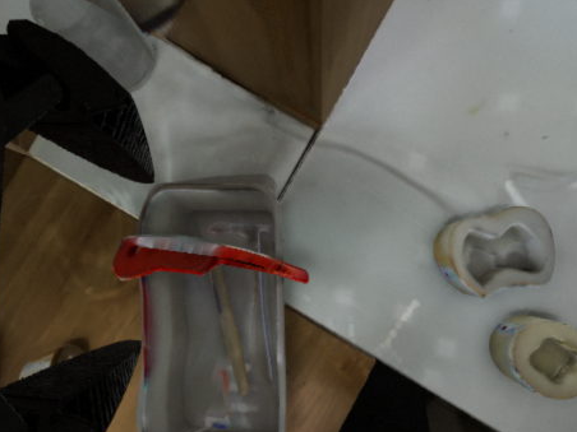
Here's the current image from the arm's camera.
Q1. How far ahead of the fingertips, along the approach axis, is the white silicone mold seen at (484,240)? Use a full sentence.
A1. For the fingertips to be even with the white silicone mold seen at (484,240), the arm must advance 11.7 centimetres.

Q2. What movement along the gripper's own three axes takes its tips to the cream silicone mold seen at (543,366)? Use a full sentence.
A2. In gripper coordinates, the offset from the fingertips to the cream silicone mold seen at (543,366) is 29.7 centimetres to the right, 8.9 centimetres down and 11.1 centimetres forward.

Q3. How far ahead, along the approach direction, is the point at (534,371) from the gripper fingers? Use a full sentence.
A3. Moving straight along its axis, the tool tip reaches the level of the point at (534,371) after 9.9 centimetres.

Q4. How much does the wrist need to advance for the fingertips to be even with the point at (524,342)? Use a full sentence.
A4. The gripper's remaining advance to be level with the point at (524,342) is 9.9 centimetres.

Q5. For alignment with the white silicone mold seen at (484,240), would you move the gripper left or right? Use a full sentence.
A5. With the gripper as reference, the white silicone mold seen at (484,240) sits to the right.

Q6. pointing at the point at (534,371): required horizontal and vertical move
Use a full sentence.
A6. Pointing the fingers straight at the point at (534,371) calls for a shift of 28.2 centimetres to the right and 9.0 centimetres down.

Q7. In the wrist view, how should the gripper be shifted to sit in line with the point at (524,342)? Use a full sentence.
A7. The horizontal and vertical correction to target the point at (524,342) is 27.5 centimetres to the right and 6.7 centimetres down.

